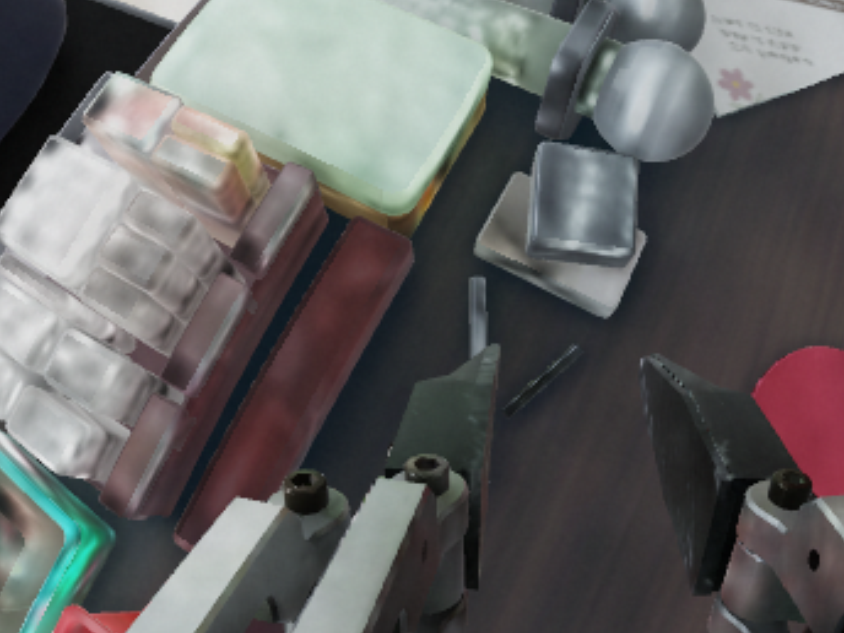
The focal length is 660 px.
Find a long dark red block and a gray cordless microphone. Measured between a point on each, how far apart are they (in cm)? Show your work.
Long dark red block: at (295, 379), depth ≈ 23.6 cm
Gray cordless microphone: at (658, 121), depth ≈ 25.5 cm
Difference across the image ≈ 17.3 cm
Depth difference = 25.5 - 23.6 = 1.9 cm
Straight-line distance = √(difference across the image² + depth difference²) = √(17.3² + 1.9²) = 17.4 cm
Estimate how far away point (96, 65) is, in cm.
56.2
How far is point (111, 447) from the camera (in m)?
0.21
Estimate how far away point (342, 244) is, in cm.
25.3
